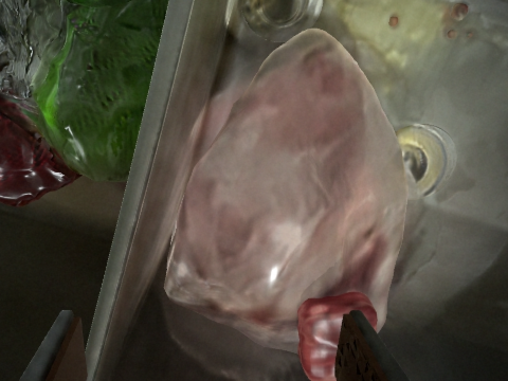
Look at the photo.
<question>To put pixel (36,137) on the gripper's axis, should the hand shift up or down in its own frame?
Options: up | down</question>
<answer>up</answer>
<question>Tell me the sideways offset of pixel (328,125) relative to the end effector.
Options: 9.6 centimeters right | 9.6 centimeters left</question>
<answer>9.6 centimeters right</answer>
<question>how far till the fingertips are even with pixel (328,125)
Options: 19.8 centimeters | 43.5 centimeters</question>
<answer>19.8 centimeters</answer>
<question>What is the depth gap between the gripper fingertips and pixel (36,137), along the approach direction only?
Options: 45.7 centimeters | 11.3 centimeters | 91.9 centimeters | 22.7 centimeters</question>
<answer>22.7 centimeters</answer>
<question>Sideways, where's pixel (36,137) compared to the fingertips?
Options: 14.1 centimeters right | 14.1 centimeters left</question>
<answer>14.1 centimeters left</answer>
